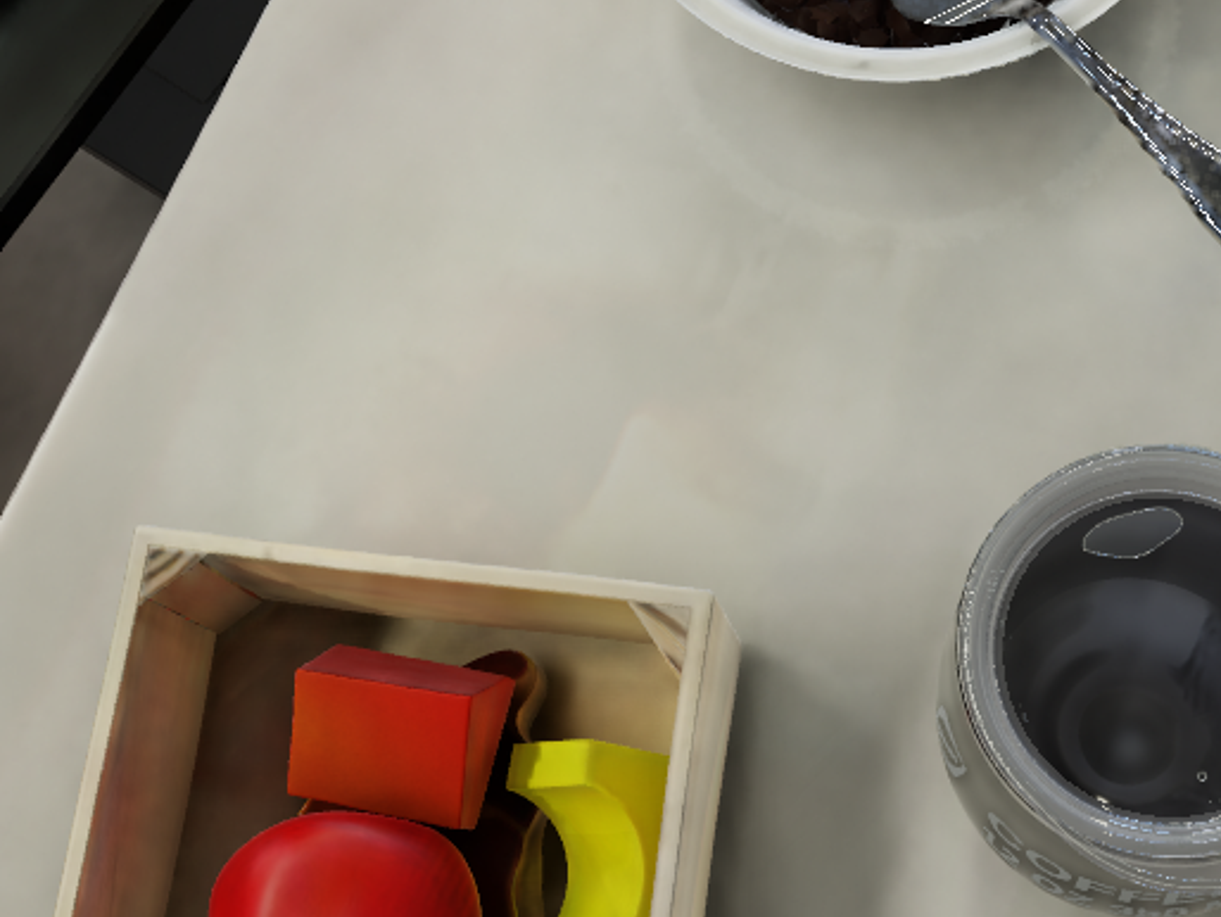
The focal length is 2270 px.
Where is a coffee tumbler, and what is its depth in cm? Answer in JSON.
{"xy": [1124, 644], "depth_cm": 43.7}
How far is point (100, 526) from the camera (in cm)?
57.8
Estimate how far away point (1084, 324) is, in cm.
57.3
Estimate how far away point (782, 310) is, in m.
0.582
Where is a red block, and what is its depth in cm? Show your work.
Position in the image: (450, 723)
Endpoints: (295, 715), (494, 755)
Size in pixels = √((494 − 295)² + (755 − 715)²) = 203 px
Actual size ≈ 4.8 cm
Depth = focal length × actual size / size in pixels = 2270 × 4.8 / 203 = 53.7 cm
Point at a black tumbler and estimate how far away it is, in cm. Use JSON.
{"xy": [1101, 887], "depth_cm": 45.4}
